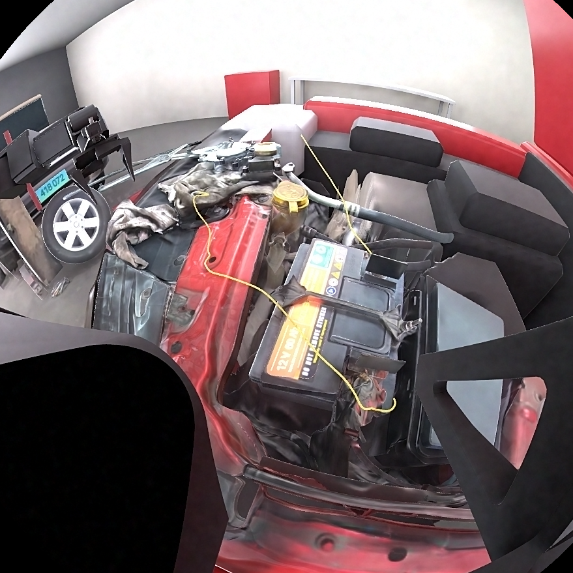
1. Compared with the window regulator at (238,151), is the point at (412,141) farther from the camera? Answer yes or no.
yes
2. Report the depth value at the point at (440,229). Write numbers in words.
fifty-five centimetres
3. Depth to the hose at (427,234), please. Write numbers in words.
forty-eight centimetres
